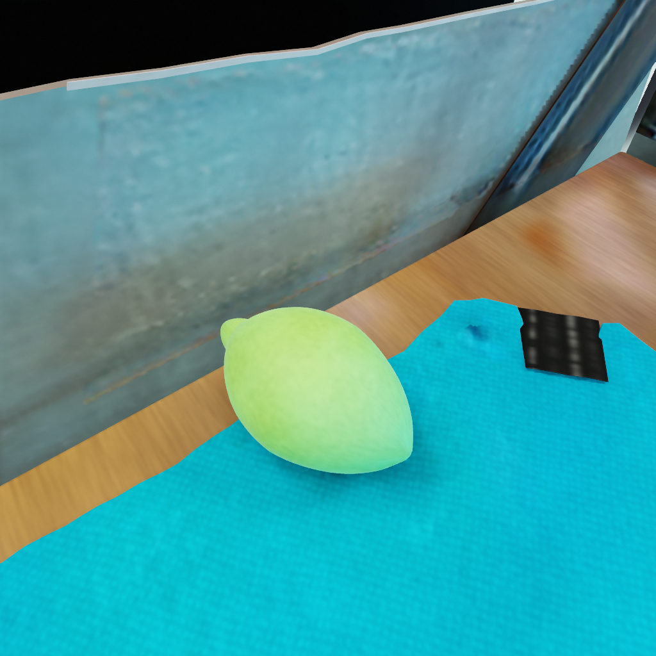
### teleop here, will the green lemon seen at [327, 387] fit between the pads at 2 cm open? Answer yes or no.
no

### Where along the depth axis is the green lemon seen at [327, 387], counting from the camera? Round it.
14 cm

